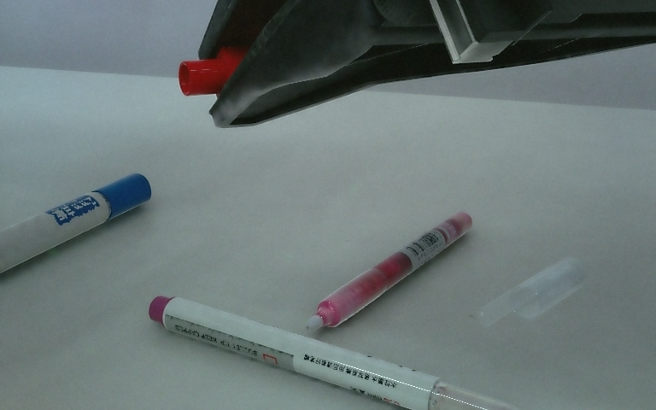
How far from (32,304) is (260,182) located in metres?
0.168

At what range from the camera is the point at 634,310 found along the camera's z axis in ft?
0.895

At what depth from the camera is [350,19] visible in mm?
146

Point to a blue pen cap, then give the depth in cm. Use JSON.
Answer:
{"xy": [120, 189], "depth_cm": 36.3}

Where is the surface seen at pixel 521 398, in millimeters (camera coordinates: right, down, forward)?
(55, 55, 219)

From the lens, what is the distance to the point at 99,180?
1.401ft

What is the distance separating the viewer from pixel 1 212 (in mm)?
376

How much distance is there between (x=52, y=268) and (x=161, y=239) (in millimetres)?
49

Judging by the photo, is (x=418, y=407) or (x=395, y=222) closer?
(x=418, y=407)

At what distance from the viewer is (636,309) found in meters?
0.273

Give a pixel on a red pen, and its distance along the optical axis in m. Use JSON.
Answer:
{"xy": [348, 295], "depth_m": 0.263}

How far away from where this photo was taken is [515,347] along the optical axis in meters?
0.248

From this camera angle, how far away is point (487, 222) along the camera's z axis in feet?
1.184

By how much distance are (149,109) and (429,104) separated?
0.225m

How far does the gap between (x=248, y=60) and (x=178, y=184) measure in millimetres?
245

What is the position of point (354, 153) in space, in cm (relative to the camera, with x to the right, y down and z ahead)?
(1.7, -3.2, 48.4)

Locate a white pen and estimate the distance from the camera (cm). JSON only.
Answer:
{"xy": [370, 375], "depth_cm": 21.5}

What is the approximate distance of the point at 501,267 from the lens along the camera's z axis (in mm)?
310

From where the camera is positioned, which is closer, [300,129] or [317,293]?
[317,293]

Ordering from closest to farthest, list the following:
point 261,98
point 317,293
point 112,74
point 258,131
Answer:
point 261,98
point 317,293
point 258,131
point 112,74
